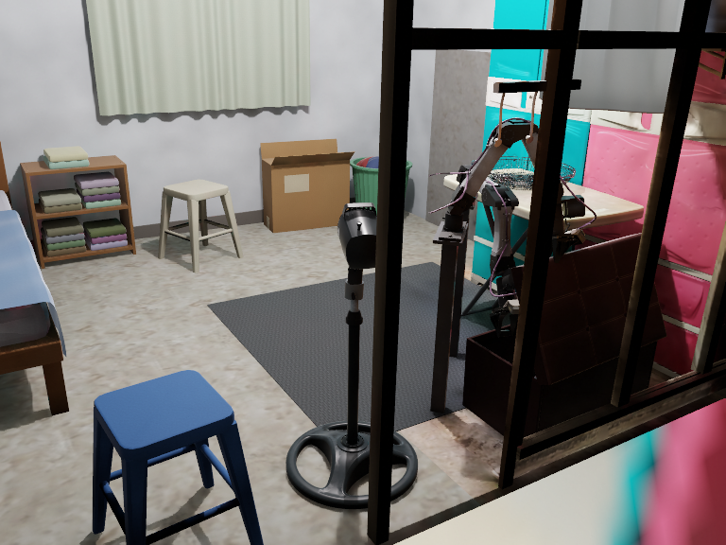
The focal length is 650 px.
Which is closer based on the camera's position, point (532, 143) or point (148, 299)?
point (532, 143)

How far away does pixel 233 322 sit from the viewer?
316.5 centimetres

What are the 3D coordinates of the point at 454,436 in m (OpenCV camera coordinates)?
(0.329, 0.591, 2.342)

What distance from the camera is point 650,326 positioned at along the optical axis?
2.34 metres

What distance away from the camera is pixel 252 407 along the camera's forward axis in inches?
97.82

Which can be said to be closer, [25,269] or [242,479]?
[242,479]

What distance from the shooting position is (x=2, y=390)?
2558 mm

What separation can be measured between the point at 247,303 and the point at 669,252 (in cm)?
200.6

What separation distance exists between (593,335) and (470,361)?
460 mm

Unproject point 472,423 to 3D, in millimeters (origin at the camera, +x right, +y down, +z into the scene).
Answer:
(407, 563, 2424)

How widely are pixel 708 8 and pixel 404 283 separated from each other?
216.5cm

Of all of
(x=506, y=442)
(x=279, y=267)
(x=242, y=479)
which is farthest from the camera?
(x=279, y=267)

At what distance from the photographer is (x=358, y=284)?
1926 millimetres

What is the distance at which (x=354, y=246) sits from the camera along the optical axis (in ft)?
5.84

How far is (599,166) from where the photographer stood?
284.5cm

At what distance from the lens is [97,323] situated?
3.13 meters

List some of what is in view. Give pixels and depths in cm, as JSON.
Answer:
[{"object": "black motor housing", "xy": [361, 233], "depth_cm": 178.0}]

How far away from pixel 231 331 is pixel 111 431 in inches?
59.11
